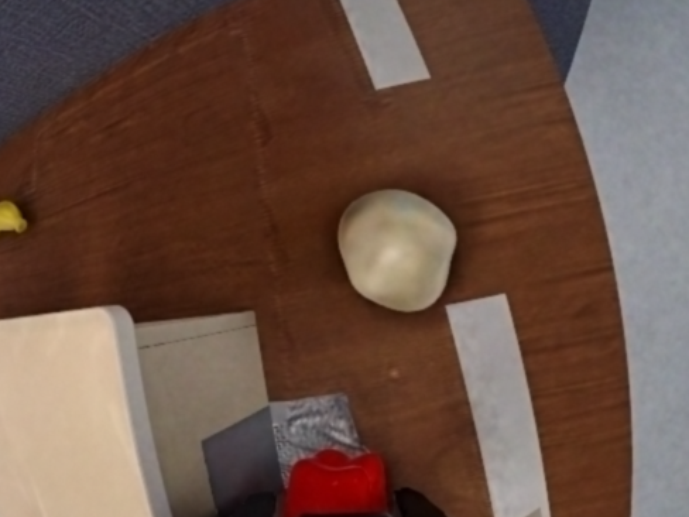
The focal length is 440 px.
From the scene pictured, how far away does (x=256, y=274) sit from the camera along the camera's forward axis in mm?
218

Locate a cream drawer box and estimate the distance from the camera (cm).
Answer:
[103, 476], 12.1 cm

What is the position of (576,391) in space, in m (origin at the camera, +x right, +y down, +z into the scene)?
(0.101, 0.059, 0.167)

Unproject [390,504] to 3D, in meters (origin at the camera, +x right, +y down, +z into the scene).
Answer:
(0.024, 0.122, 0.192)

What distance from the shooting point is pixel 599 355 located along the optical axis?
0.164 meters

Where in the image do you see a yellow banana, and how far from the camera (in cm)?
(7, 211), 27.6 cm

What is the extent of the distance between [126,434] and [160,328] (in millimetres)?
44

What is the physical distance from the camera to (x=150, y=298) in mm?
242

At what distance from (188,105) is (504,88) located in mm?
176

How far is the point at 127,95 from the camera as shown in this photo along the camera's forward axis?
0.255 metres

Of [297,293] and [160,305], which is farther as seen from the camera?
[160,305]

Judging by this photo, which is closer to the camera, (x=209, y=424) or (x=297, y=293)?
(x=209, y=424)

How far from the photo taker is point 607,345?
163 mm

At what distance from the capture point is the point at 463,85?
18.5 cm

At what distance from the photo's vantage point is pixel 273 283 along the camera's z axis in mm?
215

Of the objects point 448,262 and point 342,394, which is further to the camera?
point 342,394

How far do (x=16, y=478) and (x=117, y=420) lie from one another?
9.8 cm

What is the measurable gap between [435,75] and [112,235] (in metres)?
0.216

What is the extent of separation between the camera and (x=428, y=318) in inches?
7.47
